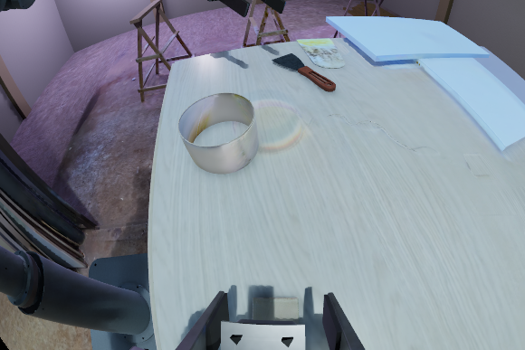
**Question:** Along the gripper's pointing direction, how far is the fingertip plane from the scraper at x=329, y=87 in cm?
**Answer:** 26.4

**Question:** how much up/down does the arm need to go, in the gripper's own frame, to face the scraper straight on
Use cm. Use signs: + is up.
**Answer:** 28.1

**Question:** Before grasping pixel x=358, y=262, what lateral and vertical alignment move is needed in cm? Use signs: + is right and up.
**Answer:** 9.4, 0.2

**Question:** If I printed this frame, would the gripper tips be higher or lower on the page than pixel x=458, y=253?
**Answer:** lower

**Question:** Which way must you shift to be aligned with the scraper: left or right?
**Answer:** right

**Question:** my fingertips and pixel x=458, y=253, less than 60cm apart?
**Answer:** yep

